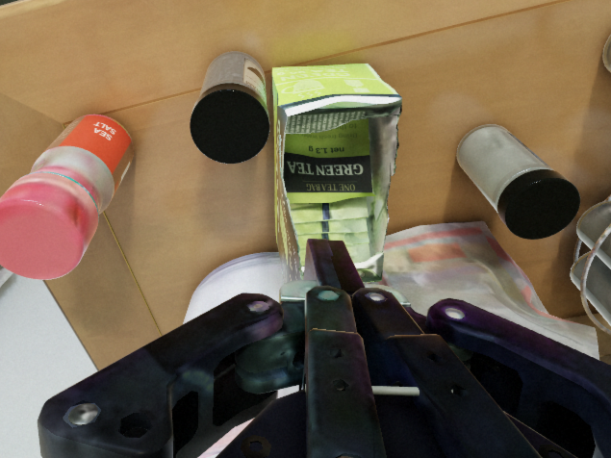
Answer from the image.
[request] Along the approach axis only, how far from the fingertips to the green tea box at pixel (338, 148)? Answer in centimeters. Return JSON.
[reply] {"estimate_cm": 17.5}
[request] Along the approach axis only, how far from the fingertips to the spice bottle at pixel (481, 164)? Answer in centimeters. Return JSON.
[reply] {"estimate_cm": 17.3}
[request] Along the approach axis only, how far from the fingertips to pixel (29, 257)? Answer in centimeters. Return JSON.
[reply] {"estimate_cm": 8.8}
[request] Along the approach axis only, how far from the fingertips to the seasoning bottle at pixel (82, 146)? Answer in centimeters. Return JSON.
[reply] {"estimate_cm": 15.2}
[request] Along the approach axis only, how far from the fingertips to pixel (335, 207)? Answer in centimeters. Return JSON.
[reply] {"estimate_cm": 18.3}
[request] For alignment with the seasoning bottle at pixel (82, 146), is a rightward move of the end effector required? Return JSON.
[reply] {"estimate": false}
